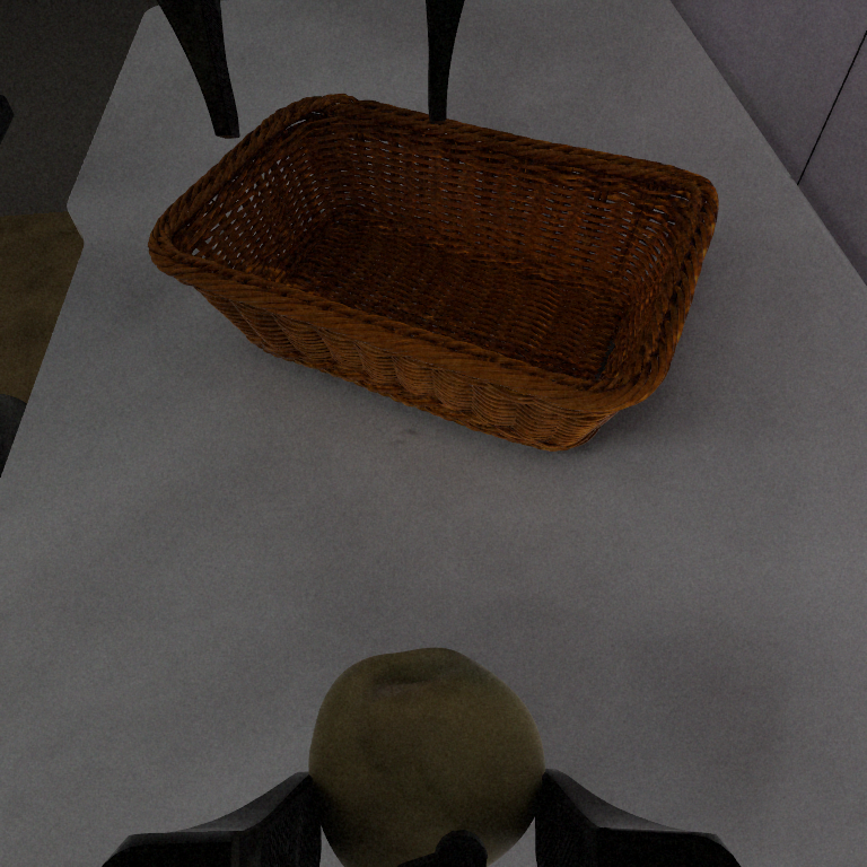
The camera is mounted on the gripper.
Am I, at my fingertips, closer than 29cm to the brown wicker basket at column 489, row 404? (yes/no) yes
